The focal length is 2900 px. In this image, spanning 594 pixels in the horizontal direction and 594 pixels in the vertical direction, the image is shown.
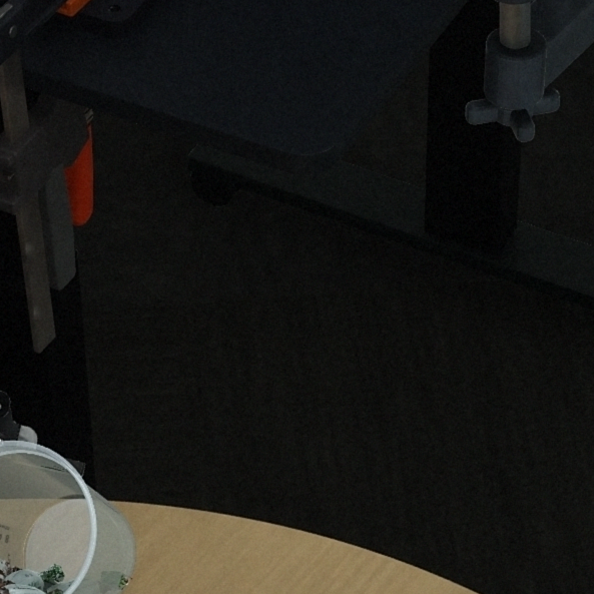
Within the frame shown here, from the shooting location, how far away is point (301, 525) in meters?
2.664

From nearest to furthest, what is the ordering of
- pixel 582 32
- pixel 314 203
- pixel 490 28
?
1. pixel 582 32
2. pixel 490 28
3. pixel 314 203

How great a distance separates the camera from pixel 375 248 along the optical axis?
294.9 cm

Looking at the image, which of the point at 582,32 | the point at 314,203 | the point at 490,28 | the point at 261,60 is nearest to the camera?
the point at 582,32

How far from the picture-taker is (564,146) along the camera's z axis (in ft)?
10.078

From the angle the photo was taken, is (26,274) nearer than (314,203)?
Yes

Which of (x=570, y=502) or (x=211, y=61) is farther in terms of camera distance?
(x=570, y=502)

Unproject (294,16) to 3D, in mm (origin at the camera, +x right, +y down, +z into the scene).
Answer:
(-1, -166, 1725)

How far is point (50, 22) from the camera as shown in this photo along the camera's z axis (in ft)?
5.657

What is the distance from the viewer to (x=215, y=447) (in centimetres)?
273.8

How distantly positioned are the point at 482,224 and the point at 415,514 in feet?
1.042

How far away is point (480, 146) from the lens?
2.764m

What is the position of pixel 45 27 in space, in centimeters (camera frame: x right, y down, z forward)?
(-14.9, -15.9, 172.1)

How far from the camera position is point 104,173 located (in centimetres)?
303.1

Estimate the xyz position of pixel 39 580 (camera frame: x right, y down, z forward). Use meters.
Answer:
(-0.134, 0.148, 1.513)

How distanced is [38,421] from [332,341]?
2.787 feet

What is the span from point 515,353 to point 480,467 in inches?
6.34

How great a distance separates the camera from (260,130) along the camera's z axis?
1645 millimetres

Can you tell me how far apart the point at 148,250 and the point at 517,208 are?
14.91 inches

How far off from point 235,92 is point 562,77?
152.7cm

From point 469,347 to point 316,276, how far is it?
18.1 centimetres

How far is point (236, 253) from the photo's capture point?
9.648ft

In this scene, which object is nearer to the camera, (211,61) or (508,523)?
(211,61)
